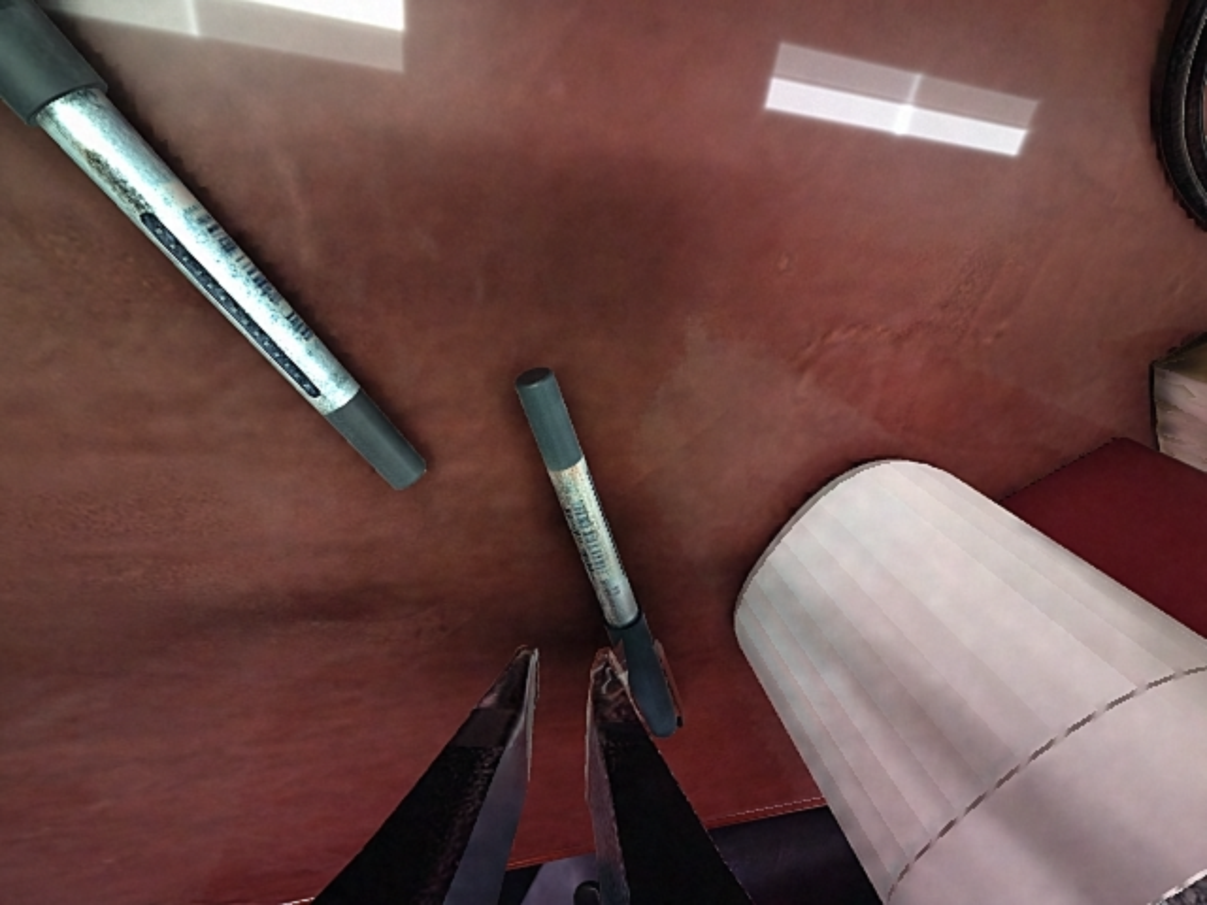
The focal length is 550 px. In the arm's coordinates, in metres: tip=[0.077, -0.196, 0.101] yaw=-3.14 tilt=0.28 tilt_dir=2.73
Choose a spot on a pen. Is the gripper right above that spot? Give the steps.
Pen: at (547, 411)
Where the gripper would land: (532, 525)
Error right in the image ≈ 0.003 m
Error up in the image ≈ 0.036 m
Image right, in the arm's axes = (cos(yaw), sin(yaw)) = (cos(-3.14), sin(-3.14)) = (-1.000, -0.002)
Image up, in the arm's axes = (-sin(yaw), cos(yaw)) = (0.002, -1.000)
Move = error right × image right + error up × image up = 0.003 × (-1.000, -0.002) + 0.036 × (0.002, -1.000) = (-0.003, -0.036) m
New position = tip + move = (0.077, -0.196) + (-0.003, -0.036) = (0.074, -0.232) m
Distance to move = √((-0.003)² + (-0.036)²) = 0.036 m
Lined up (within 0.02 m)? 0.036 ≥ 0.02, so no
